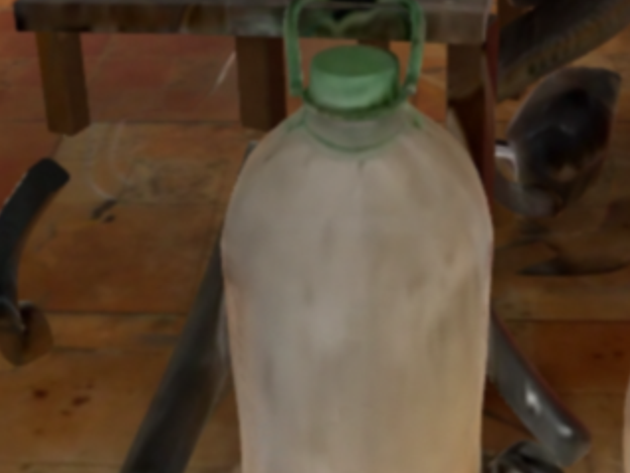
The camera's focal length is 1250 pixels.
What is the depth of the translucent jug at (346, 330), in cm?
74.1
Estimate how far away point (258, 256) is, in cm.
71.3
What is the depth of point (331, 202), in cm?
70.0
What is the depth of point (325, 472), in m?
0.764
